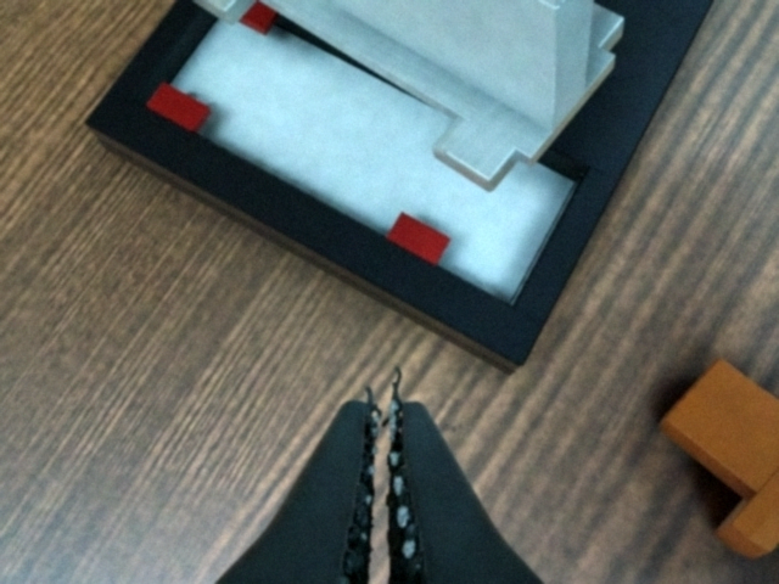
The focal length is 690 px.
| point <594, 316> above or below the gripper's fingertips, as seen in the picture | above |
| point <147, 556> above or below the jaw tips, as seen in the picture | below |
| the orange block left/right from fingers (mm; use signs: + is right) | 104 |
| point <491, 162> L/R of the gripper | right |
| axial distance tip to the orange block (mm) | 86 |
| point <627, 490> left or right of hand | right |
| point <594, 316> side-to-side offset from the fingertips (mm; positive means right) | 69 |
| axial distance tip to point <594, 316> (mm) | 117 |
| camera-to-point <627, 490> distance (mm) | 219 |
